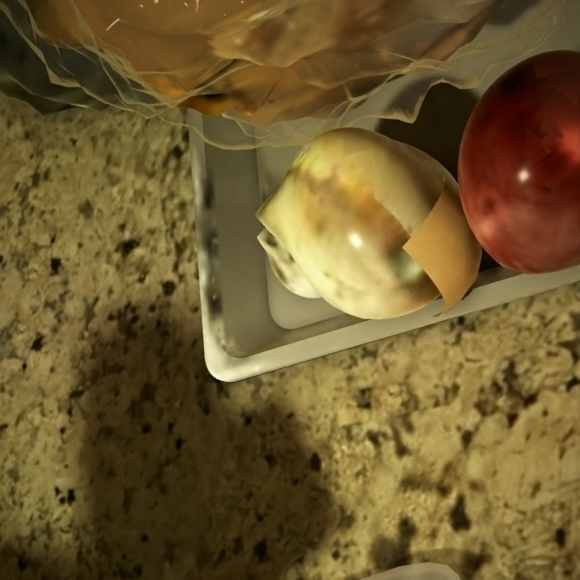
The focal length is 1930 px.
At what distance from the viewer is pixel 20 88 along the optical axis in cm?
104.7

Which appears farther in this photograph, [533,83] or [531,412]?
[531,412]

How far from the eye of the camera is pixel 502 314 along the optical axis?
85.5 cm

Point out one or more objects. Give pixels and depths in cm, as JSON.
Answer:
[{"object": "white onion", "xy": [372, 252], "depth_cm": 80.4}]

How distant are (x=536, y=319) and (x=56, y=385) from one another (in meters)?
0.29

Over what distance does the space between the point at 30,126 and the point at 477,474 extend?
1.198ft

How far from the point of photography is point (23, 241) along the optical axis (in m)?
1.06

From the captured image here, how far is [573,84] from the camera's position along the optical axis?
73.6 cm

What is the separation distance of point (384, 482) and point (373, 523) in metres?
0.02

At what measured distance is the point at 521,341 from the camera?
846mm

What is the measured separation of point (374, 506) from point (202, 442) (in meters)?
0.11

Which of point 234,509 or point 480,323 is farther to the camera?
point 234,509

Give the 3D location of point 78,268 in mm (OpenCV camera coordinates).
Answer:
(-113, -12, 1027)

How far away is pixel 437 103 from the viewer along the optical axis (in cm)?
89.7

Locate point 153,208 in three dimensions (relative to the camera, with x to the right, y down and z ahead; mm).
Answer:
(-71, -43, 1001)

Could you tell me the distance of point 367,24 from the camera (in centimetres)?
78.6

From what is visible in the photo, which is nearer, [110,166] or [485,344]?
[485,344]

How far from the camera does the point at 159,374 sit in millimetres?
974
